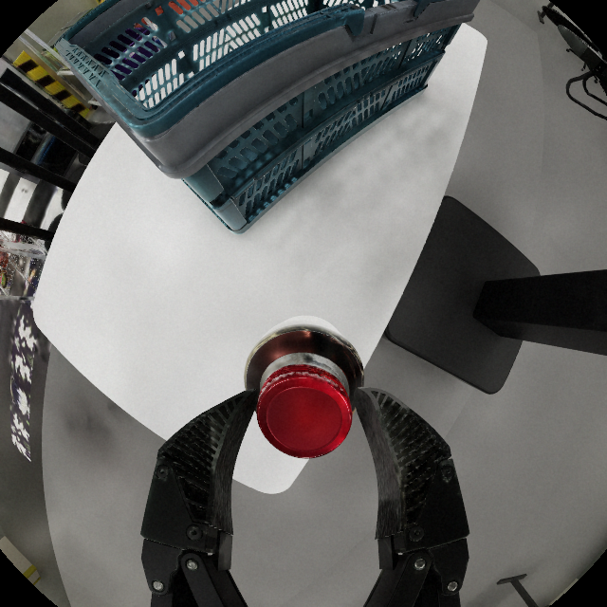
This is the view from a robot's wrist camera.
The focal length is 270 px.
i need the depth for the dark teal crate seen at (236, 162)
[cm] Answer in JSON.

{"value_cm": 34}

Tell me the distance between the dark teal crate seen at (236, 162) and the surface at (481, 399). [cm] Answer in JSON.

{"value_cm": 148}

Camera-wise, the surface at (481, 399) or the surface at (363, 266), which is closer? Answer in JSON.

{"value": "surface at (363, 266)"}

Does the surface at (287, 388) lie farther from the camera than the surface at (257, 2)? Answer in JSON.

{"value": false}

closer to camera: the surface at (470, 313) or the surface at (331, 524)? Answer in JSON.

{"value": "surface at (470, 313)"}

